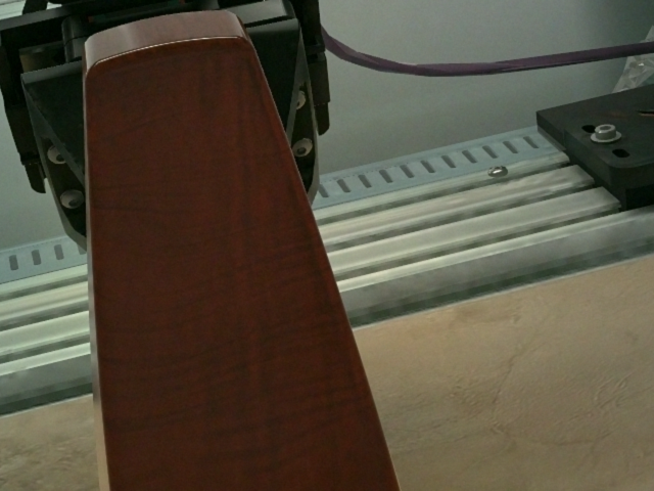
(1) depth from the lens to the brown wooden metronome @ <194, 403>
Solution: 36.5 centimetres
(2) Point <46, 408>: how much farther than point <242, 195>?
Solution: 25.3 centimetres
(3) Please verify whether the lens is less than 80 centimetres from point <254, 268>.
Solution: yes
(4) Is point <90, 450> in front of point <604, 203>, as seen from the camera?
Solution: yes
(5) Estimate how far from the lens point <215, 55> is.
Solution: 34.9 centimetres
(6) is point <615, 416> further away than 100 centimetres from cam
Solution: no
